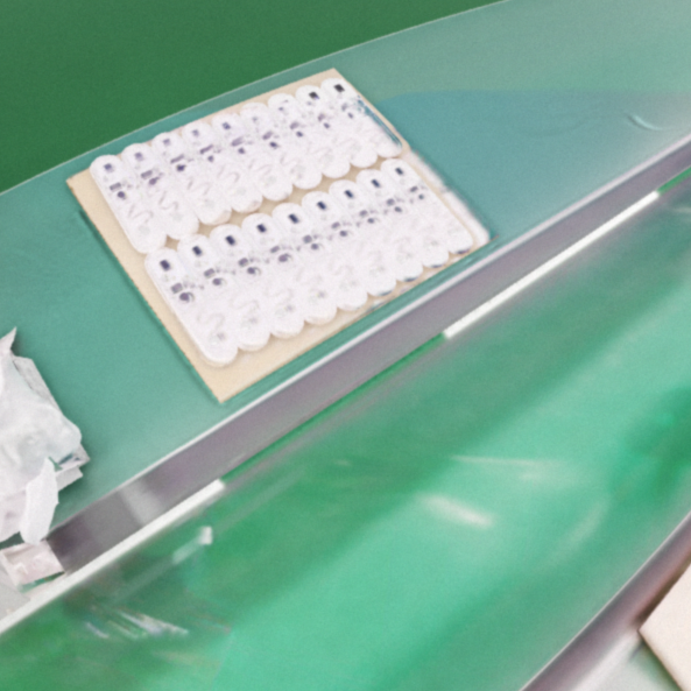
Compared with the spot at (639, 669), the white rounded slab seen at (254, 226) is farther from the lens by 13.4 cm.
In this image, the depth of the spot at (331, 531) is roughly 62.0 cm.
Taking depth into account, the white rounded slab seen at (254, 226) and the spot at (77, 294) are 19.0 cm apart.
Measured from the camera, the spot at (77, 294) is 66.9 cm away.
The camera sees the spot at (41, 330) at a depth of 64.5 cm.
